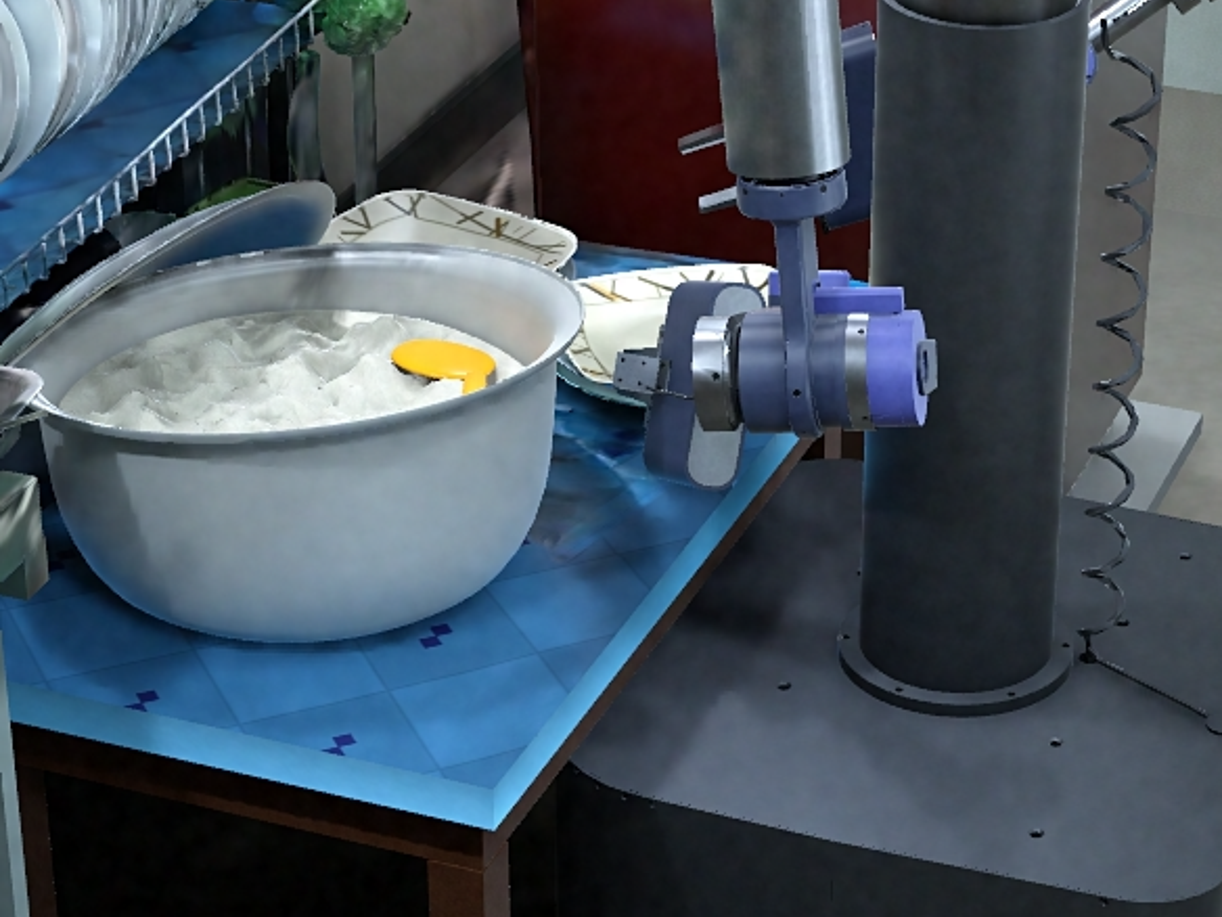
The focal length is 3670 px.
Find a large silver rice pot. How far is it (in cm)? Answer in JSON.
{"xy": [331, 528], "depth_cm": 267.1}
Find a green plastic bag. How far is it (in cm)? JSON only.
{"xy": [356, 7], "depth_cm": 328.9}
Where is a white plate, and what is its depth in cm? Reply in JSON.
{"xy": [68, 7], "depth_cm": 305.6}
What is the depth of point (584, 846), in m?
2.877
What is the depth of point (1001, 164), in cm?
271.3
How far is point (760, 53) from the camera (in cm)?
224.1
